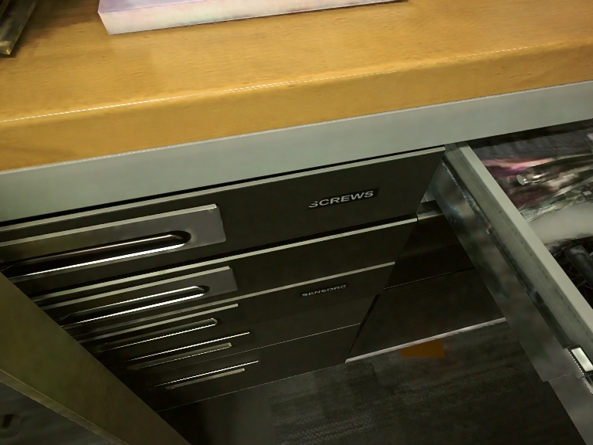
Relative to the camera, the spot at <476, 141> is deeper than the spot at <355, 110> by 0.119m.
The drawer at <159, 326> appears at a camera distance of 0.382m.
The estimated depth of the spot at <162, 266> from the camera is 0.308m.
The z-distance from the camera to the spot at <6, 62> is 0.200m.
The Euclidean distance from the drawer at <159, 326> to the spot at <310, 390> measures 0.702m.
